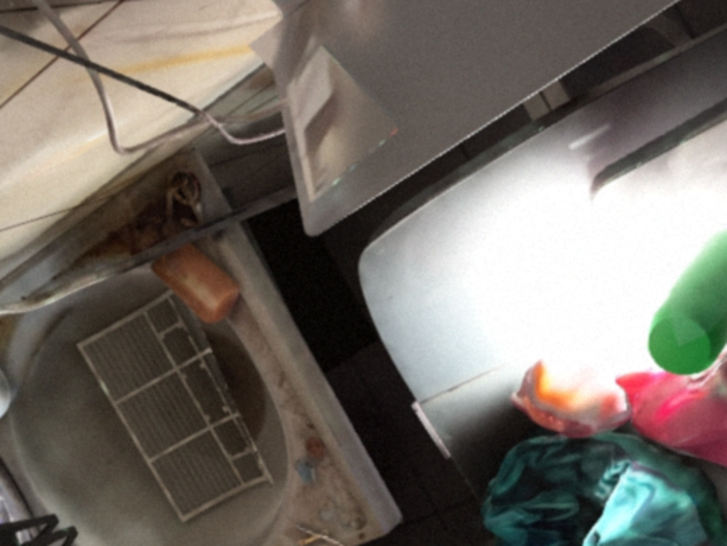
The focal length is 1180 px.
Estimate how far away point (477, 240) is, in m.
1.127
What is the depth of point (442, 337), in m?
1.193
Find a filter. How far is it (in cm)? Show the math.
Position in the image: (152, 341)
Edges: (128, 316), (234, 494)
Size in pixels = √((234 − 128)² + (494 − 316)²) = 207 px
Actual size ≈ 29.3 cm
Distance = focal length × actual size ÷ size in pixels = 1180 × 29.3 ÷ 207 = 167.0 cm
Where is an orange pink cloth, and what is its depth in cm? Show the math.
Position in the image: (548, 393)
Edges: (523, 376), (628, 395)
Size in pixels = √((628 − 523)² + (395 − 376)²) = 107 px
Actual size ≈ 10.0 cm
Distance = focal length × actual size ÷ size in pixels = 1180 × 10.0 ÷ 107 = 110.3 cm
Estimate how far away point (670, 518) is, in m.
1.086
